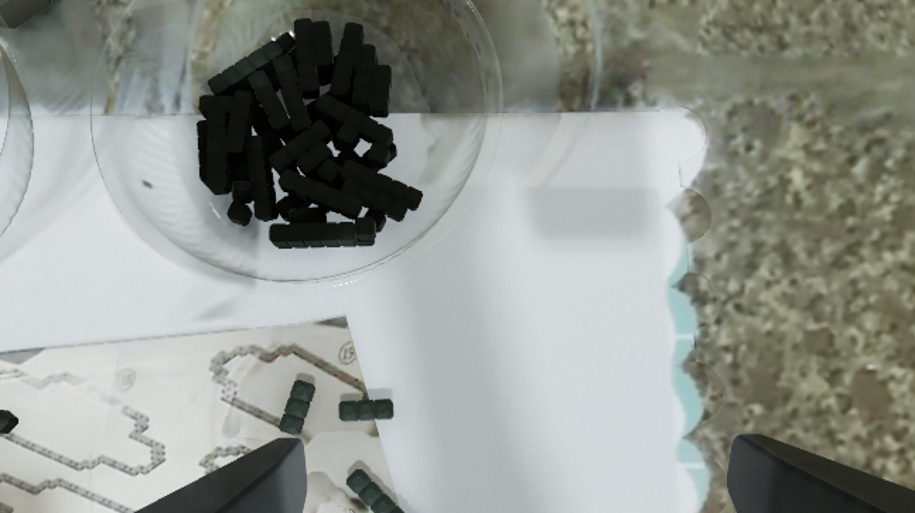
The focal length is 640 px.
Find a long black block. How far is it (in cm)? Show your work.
Position in the image: (303, 47)
Edges: (303, 18), (310, 98)
Size in the image = √((310 - 303)² + (98 - 18)²) = 80 px
Physical size ≈ 3.9 cm
Distance from the camera = focal length · physical size / size in the image = 640 · 3.9 / 80 = 31.2 cm
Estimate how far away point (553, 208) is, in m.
0.301
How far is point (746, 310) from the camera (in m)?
0.293
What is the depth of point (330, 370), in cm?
28.3
